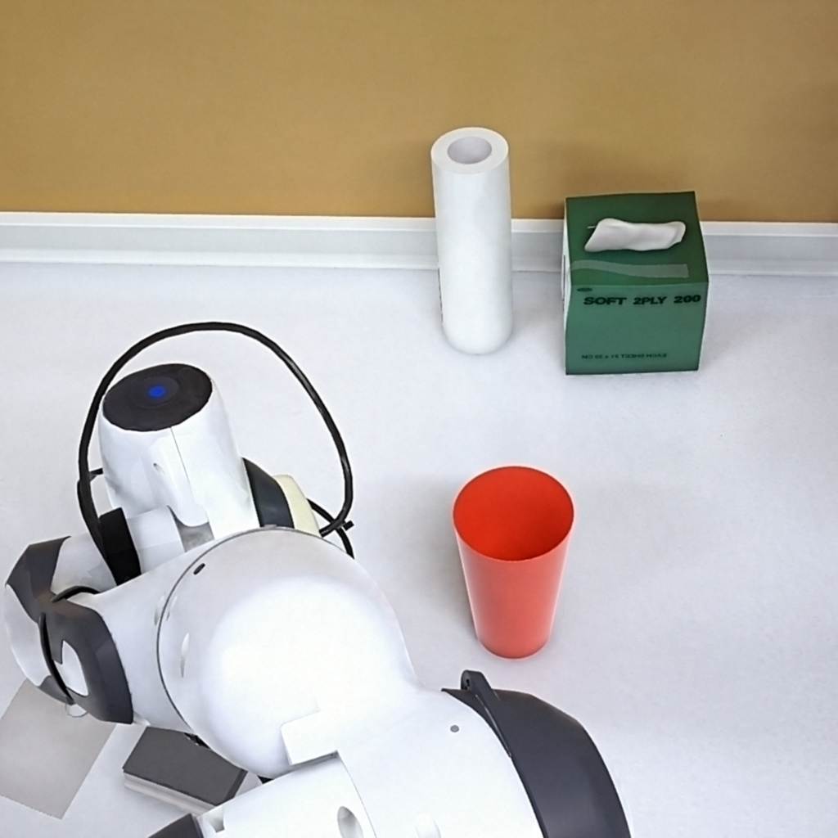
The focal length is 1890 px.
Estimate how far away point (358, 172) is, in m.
1.678
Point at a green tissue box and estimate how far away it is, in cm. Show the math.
Location: (614, 290)
Opposite edges: (631, 193), (638, 373)
Span in the image = √((638 - 631)² + (373 - 193)²) = 180 px
Actual span ≈ 15.5 cm
Depth = focal length × actual span / span in the image = 1890 × 15.5 / 180 = 162.8 cm
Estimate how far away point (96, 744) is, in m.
1.419
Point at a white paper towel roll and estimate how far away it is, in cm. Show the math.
Location: (475, 245)
Opposite edges: (437, 242), (511, 238)
Span in the image = √((511 - 437)² + (242 - 238)²) = 74 px
Actual span ≈ 6.2 cm
Depth = focal length × actual span / span in the image = 1890 × 6.2 / 74 = 158.4 cm
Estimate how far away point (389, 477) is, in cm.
157.3
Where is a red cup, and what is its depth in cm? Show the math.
Location: (503, 542)
Opposite edges: (460, 551), (562, 572)
Span in the image = √((562 - 460)² + (572 - 551)²) = 104 px
Actual span ≈ 7.9 cm
Depth = focal length × actual span / span in the image = 1890 × 7.9 / 104 = 143.6 cm
